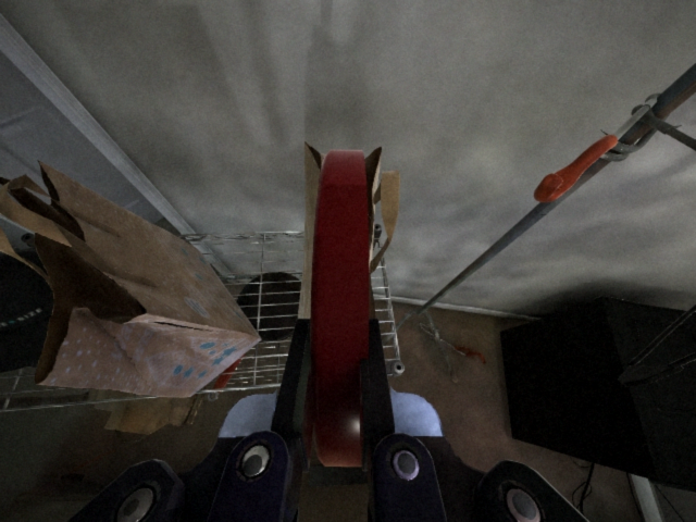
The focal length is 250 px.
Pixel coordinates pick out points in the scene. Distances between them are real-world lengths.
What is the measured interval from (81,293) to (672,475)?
5.095 ft

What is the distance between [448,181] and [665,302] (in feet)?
4.48

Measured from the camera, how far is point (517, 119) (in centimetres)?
54.0

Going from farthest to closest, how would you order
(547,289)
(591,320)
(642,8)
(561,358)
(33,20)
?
(547,289), (561,358), (591,320), (33,20), (642,8)

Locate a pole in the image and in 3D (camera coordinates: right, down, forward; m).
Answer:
[587,165], at (0.260, -0.103, 0.273)

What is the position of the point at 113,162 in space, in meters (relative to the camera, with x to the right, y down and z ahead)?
(-0.714, -0.300, 0.768)

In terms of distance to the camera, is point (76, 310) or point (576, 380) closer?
point (76, 310)

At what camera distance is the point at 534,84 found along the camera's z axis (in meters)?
0.48

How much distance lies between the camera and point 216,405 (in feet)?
4.50

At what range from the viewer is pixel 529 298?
4.551 ft

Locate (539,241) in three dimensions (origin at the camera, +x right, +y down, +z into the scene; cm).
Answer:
(70.3, -7.0, 92.3)

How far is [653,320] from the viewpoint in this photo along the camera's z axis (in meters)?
1.00

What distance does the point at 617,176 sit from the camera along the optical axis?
639mm

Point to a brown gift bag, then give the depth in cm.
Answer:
(152, 350), 37.4 cm

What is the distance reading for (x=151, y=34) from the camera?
0.47 metres

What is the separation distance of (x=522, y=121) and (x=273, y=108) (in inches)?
21.61

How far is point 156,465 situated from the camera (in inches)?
1.87

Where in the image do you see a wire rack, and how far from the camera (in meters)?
(50, 399), 0.656 meters

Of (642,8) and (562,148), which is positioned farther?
(562,148)

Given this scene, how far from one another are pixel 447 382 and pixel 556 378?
0.52 metres

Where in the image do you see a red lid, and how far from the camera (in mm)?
[347,322], 71 mm
